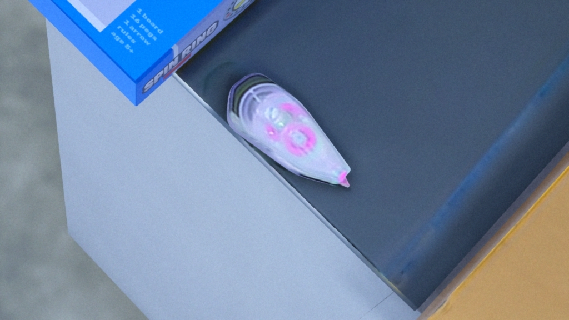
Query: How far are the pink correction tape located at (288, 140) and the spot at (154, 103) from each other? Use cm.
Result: 23.1
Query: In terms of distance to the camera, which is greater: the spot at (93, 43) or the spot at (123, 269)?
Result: spot at (123, 269)
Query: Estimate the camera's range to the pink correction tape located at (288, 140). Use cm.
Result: 84.5
